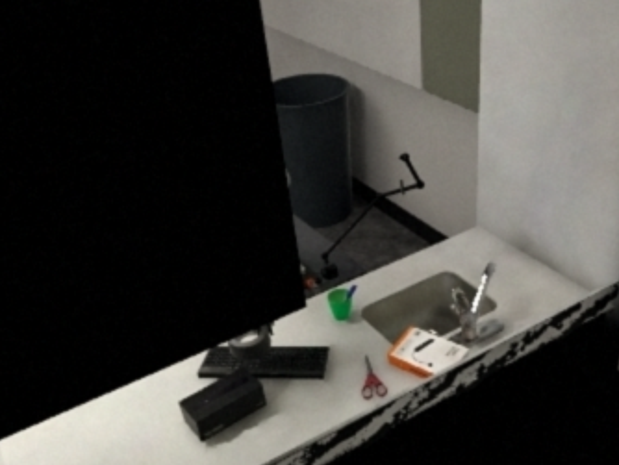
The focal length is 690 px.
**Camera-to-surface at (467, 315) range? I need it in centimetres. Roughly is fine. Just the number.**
191

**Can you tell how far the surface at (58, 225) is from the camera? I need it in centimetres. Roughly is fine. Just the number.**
107

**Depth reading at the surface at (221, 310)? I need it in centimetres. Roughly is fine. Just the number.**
129

